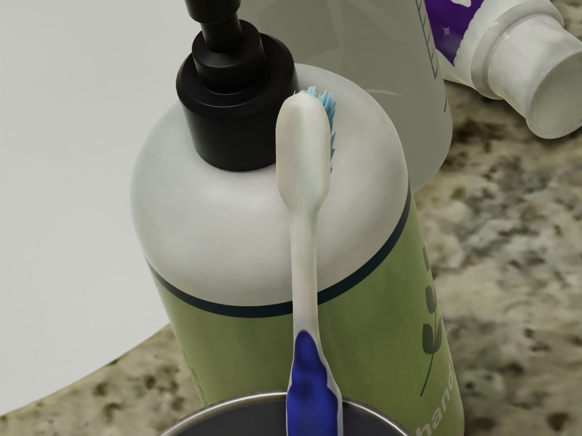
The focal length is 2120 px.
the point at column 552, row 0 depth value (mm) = 682
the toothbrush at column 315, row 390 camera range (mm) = 446
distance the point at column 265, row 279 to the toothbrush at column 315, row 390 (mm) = 43
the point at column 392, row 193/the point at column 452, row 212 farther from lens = point at column 452, row 212
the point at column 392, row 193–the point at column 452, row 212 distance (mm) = 145
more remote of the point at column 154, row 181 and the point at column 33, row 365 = point at column 33, row 365
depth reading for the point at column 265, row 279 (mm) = 481
